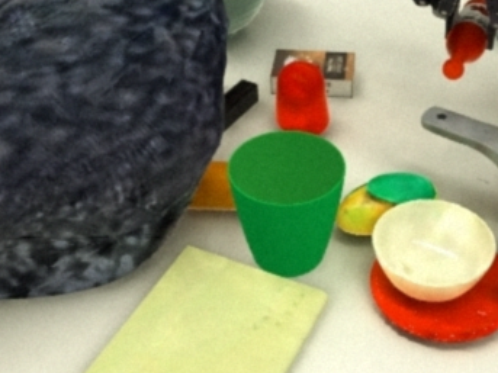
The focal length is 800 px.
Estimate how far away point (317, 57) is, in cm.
74.2
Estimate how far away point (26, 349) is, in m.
0.49
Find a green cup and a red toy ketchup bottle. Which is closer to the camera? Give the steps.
Green cup: at (286, 190), depth ≈ 57.3 cm
Red toy ketchup bottle: at (475, 29), depth ≈ 64.8 cm
Compare the depths: 57.3 < 64.8
Closer: green cup
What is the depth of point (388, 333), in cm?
51.5
